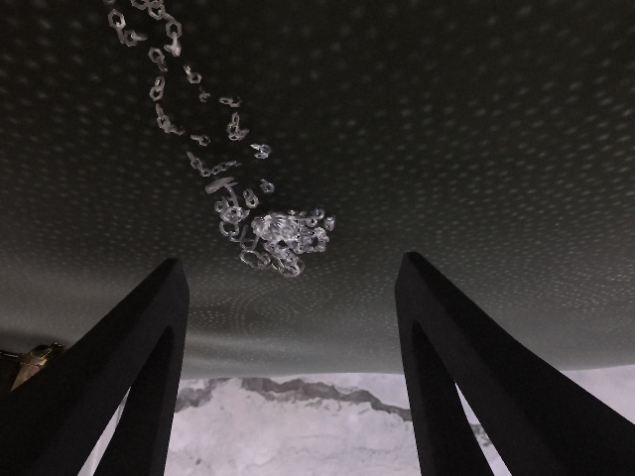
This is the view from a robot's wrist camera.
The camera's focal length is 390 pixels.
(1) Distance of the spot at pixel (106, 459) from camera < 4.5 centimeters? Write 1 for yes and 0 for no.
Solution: 0
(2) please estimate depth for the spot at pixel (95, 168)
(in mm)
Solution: 74 millimeters
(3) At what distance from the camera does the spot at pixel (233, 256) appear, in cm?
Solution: 11.1 centimeters
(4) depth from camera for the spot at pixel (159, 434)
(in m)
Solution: 0.078 meters
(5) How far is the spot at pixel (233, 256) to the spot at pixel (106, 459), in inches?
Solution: 2.2 inches
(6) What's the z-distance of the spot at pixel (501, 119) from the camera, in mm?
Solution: 66 millimeters
